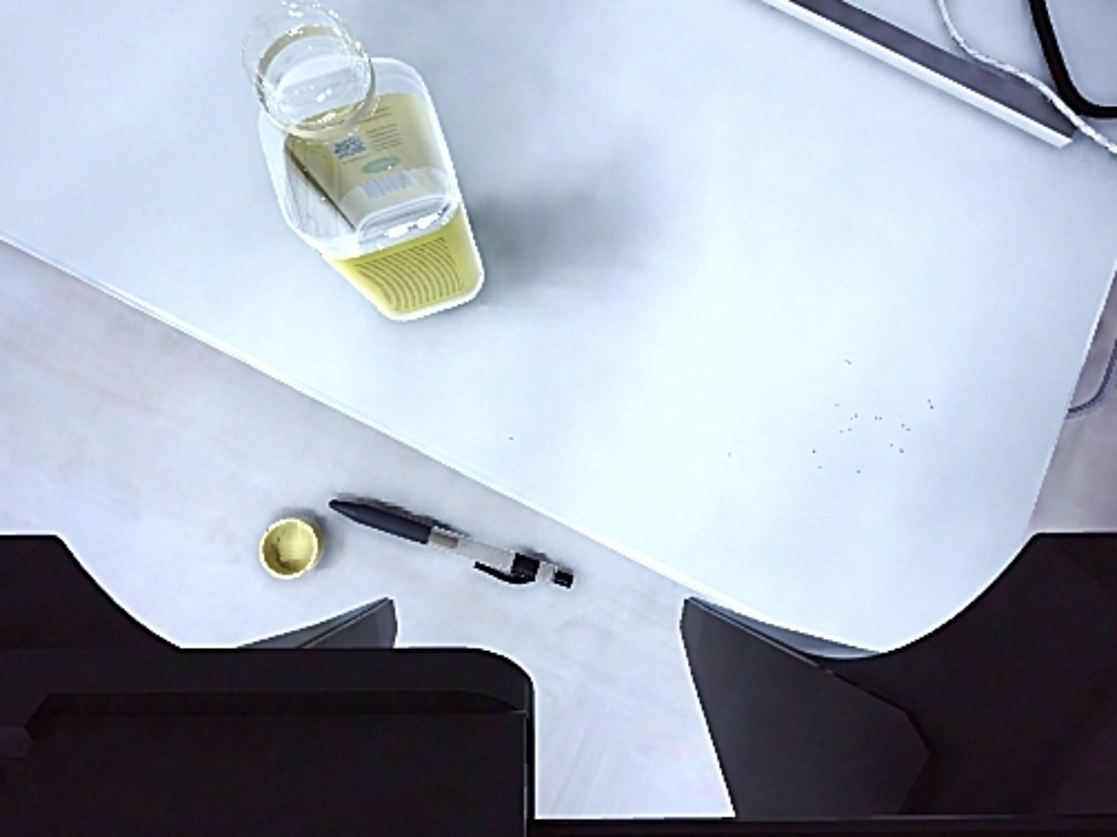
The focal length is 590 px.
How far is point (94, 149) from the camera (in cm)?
31.4
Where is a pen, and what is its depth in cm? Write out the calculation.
Position in the image: (416, 529)
Edges: (331, 507), (570, 587)
Apparent size = sqrt((570 - 331)**2 + (587 - 507)**2) = 252 px
True size ~ 13.9 cm
Distance from the camera = focal length * true size / apparent size = 590 * 13.9 / 252 = 32.5 cm
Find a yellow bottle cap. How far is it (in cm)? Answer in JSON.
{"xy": [285, 553], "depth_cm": 33.2}
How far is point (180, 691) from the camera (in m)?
0.04
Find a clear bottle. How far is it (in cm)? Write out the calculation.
Position in the image: (378, 118)
Edges: (273, 181), (441, 131)
Apparent size = sqrt((441 - 273)**2 + (181 - 131)**2) = 175 px
True size ~ 5.3 cm
Distance from the camera = focal length * true size / apparent size = 590 * 5.3 / 175 = 17.9 cm
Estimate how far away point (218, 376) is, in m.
0.35
